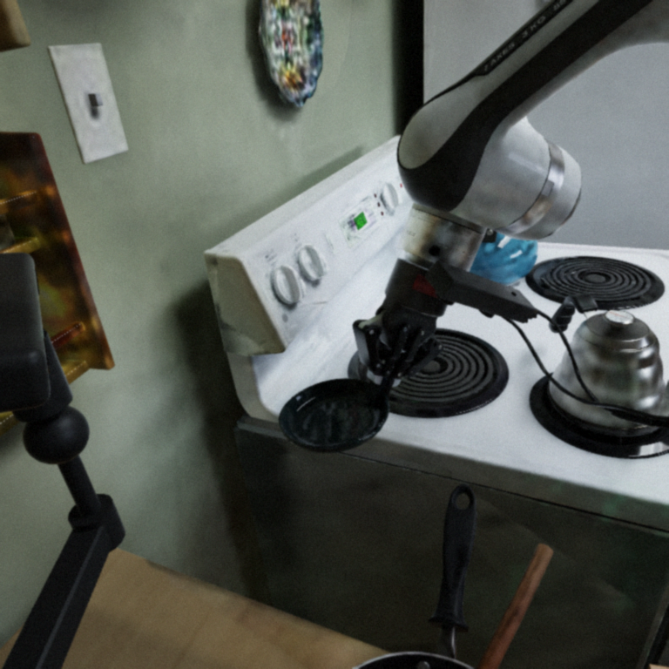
- Based on this photo, what's the distance between the black frying pan seen at column 450, row 619 and the stove knob seen at column 290, row 288?
A) 68.8 cm
B) 41.6 cm
- B) 41.6 cm
- Work out how far the black frying pan seen at column 450, row 619 is from the camera's viewpoint.
A) 46.8 cm
B) 22.6 cm
C) 200.1 cm
D) 96.8 cm
- A) 46.8 cm
- Next: depth of the stove knob seen at column 290, row 288 minus depth of the wooden spoon seen at column 492, row 653.
A) 25.1 cm
B) 38.8 cm
- A) 25.1 cm
- What margin of depth does the point at column 314, row 36 have over the point at column 314, row 437?
A) 70.7 cm
B) 318.7 cm
C) 150.1 cm
D) 33.3 cm
- D) 33.3 cm
